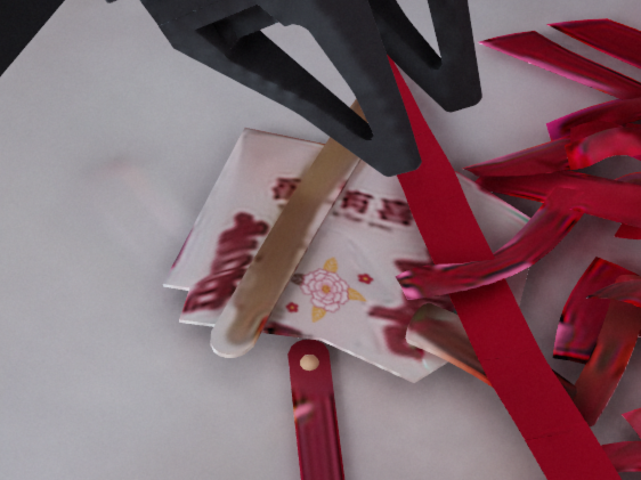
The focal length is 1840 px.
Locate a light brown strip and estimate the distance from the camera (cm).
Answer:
(300, 212), 63.3 cm

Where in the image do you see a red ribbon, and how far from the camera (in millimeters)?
(619, 195), 627 millimeters

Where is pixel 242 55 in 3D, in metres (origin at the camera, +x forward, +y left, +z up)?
(0.531, 0.023, 0.053)

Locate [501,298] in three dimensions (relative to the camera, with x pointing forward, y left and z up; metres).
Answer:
(0.600, -0.059, -0.019)

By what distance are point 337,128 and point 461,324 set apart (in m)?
0.092

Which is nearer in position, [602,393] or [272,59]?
[272,59]

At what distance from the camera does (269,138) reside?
2.190ft

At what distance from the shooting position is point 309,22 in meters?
0.497

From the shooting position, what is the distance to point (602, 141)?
2.110 ft

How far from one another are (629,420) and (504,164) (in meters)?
0.118

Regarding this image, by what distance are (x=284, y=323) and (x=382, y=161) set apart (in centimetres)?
8.1

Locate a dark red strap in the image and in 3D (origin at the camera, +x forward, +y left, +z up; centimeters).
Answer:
(314, 377), at (59.9, 0.2, -4.5)

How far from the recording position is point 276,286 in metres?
0.604

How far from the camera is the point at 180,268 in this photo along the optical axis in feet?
2.035

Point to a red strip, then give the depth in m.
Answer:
(501, 328), 0.591 m

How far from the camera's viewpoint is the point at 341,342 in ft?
1.931

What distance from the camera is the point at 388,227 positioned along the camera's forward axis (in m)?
0.633

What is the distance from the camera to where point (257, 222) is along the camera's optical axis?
634mm

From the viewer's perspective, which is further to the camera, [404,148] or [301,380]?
[301,380]

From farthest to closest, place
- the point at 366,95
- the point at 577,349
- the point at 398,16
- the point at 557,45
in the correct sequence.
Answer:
the point at 557,45 > the point at 577,349 > the point at 398,16 > the point at 366,95

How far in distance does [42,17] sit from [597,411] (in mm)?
968
